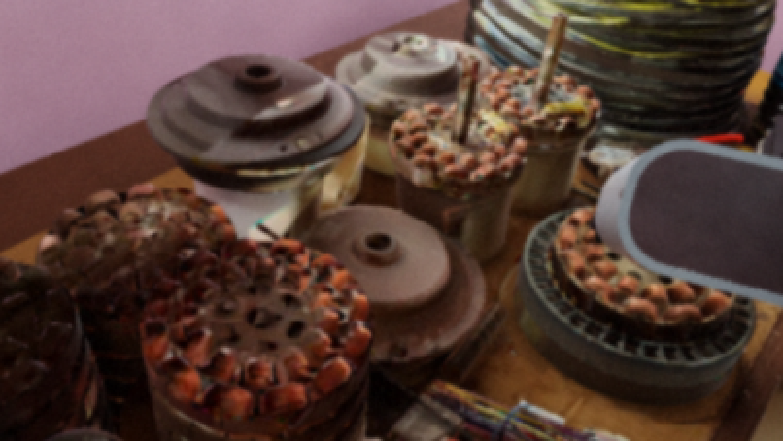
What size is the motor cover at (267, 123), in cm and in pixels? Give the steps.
Real size ≈ 16.5 cm
Endpoints: (145, 123), (366, 123)
Size in pixels = 366 - 145 = 221 px
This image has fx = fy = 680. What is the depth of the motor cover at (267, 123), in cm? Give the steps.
Depth = focal length * real size / size in pixels = 680 * 16.5 / 221 = 50.8 cm
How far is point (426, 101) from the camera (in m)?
0.645
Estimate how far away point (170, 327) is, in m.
0.338
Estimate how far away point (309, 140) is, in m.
0.489
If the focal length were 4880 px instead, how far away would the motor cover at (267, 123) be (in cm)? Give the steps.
Depth = focal length * real size / size in pixels = 4880 * 16.5 / 221 = 364.3 cm
